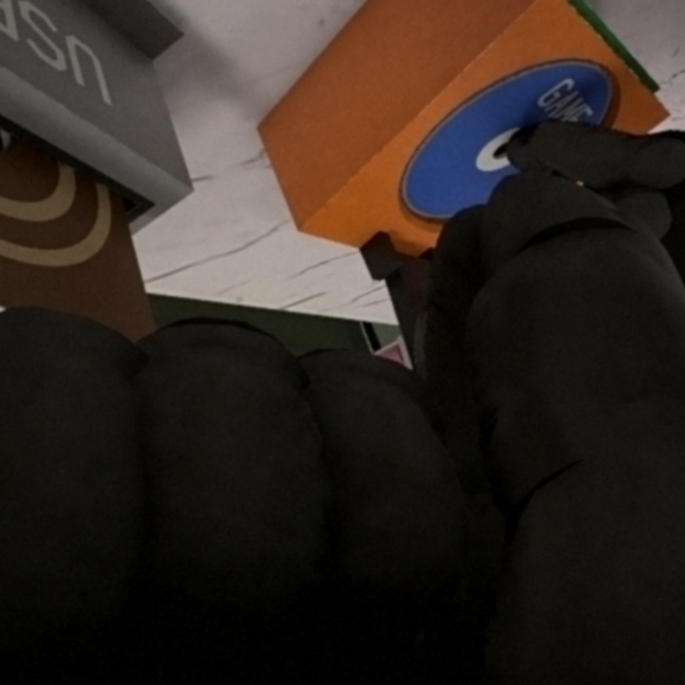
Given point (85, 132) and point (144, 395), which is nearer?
point (144, 395)

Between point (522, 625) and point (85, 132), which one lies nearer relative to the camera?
point (522, 625)

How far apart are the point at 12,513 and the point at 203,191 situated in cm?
39.8

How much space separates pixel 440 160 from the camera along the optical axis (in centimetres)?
33.9

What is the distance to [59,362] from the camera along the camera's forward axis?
1.84 inches

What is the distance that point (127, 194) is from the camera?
0.264m

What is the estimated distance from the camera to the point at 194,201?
1.378 feet

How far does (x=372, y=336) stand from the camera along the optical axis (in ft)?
4.305

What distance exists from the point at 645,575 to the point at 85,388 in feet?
0.130

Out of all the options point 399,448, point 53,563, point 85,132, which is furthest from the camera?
point 85,132

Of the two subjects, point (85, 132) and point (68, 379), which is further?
point (85, 132)

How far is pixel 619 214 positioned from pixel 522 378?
3.2 cm

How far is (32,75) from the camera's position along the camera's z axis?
211 mm

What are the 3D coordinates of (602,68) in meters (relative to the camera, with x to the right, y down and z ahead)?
(0.127, -0.134, 0.321)

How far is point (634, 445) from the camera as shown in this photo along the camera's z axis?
5.5 centimetres

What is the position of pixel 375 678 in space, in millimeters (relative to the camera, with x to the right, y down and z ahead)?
(4, 42, 86)

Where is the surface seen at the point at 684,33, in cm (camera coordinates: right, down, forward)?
(23.0, -20.8, 44.3)

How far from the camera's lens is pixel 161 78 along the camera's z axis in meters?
0.330

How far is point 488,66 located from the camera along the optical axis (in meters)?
0.290

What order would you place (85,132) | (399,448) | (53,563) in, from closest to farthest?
1. (53,563)
2. (399,448)
3. (85,132)

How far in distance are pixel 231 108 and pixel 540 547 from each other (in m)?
0.351

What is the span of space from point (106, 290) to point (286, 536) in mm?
204

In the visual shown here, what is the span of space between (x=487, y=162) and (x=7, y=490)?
1.161 ft
